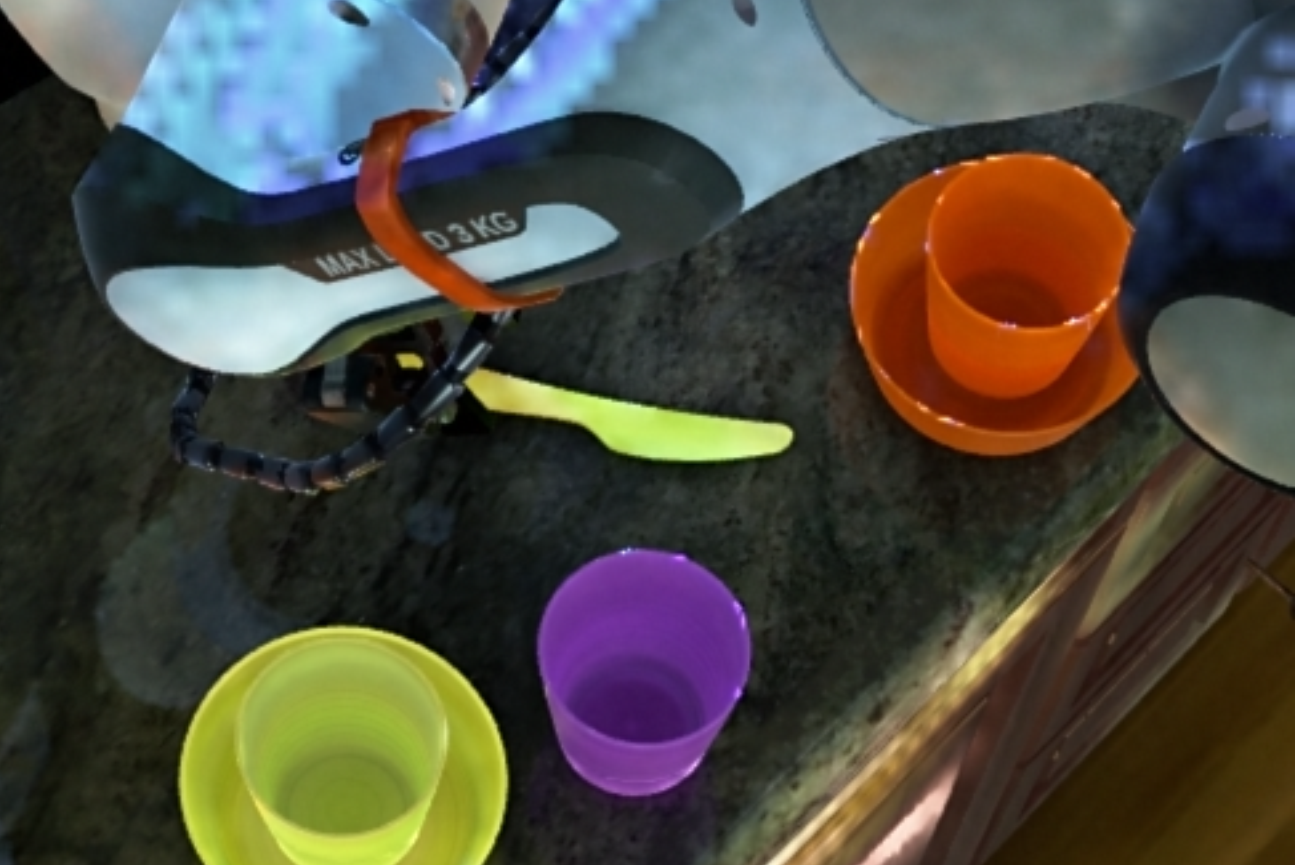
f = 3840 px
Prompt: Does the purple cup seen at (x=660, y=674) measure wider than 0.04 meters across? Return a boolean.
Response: True

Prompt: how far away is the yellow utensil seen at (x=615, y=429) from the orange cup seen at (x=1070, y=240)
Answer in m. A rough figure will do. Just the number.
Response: 0.2

